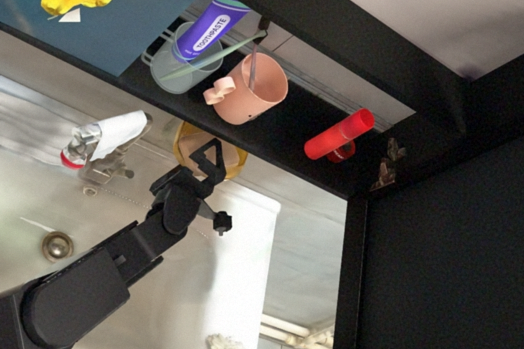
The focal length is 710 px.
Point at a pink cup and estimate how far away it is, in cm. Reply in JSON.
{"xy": [223, 96], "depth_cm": 108.4}
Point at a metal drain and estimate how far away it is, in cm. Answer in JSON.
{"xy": [60, 245], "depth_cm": 136.4}
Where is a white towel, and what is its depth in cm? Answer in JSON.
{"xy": [118, 131], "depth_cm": 110.3}
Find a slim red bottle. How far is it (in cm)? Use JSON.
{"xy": [315, 151], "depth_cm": 120.7}
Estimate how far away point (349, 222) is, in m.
1.213
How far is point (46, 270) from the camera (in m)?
0.958
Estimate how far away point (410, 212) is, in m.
1.110
